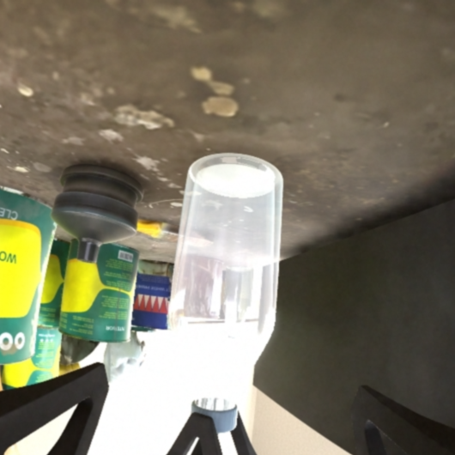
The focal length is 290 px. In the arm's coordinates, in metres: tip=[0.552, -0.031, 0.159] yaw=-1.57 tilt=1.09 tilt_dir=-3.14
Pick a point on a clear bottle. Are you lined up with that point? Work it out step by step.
Clear bottle: pixel (222, 272)
Where the gripper would land, going straight down: (257, 87)
Error right in the picture ≈ -0.009 m
Error up in the picture ≈ -0.047 m
Picture right, in the arm's axes = (cos(yaw), sin(yaw)) = (cos(-1.57), sin(-1.57)) = (0.001, -1.000)
Picture up, in the arm's axes = (-sin(yaw), cos(yaw)) = (1.000, 0.001)
Move = error right * picture right + error up * picture up = -0.009 * (0.001, -1.000) + (-0.047) * (1.000, 0.001) = (-0.047, 0.009) m
Target = tip + move = (0.552, -0.031) + (-0.047, 0.009) = (0.505, -0.022) m
Length of the move = sqrt((-0.047)^2 + 0.009^2) = 0.048 m
Lined up (within 0.02 m)? 0.048 >= 0.02, so no
